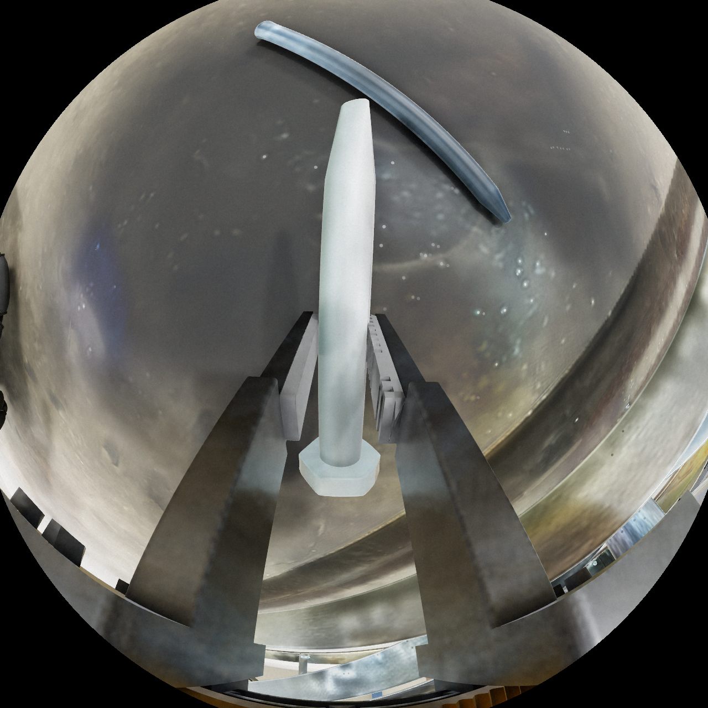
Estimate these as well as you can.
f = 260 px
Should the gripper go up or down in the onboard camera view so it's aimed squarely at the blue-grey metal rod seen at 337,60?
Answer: Up, as the camera sees it.
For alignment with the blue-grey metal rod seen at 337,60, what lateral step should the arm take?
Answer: Maybe 0.4 centimeters left.
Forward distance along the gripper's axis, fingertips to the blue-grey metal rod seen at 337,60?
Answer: Approximately 5.0 centimeters.
